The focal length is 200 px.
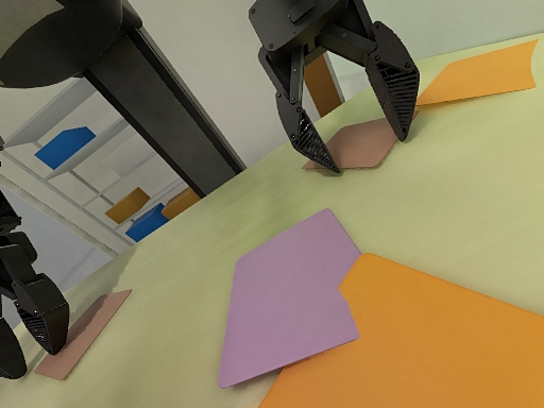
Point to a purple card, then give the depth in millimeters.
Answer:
[318, 253], 138 millimeters

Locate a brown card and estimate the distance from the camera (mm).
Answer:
[62,369], 212 mm

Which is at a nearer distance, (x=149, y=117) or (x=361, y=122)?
(x=361, y=122)

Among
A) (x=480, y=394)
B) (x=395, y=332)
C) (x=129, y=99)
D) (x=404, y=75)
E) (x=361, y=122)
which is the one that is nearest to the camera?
(x=480, y=394)

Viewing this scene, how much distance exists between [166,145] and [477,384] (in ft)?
1.843

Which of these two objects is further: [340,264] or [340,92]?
[340,92]

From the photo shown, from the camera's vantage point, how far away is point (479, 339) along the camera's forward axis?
71 millimetres

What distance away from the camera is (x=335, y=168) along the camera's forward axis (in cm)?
19.9

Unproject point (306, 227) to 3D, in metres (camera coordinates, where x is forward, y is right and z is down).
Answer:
(0.165, 0.028, 0.020)

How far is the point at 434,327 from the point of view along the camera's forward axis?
7.9 centimetres

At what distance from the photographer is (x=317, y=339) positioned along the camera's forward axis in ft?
0.319

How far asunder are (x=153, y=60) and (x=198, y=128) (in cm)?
14.7

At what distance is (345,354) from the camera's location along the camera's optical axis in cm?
8.8

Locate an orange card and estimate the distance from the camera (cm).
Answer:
(476, 72), 19.9 cm

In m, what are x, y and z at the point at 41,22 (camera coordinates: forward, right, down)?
(0.219, -0.252, -0.198)

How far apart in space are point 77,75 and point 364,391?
0.620 m

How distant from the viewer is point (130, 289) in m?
0.272

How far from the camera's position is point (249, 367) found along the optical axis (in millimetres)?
102

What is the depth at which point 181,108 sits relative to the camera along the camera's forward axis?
0.452 meters

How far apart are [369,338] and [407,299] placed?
0.025 meters
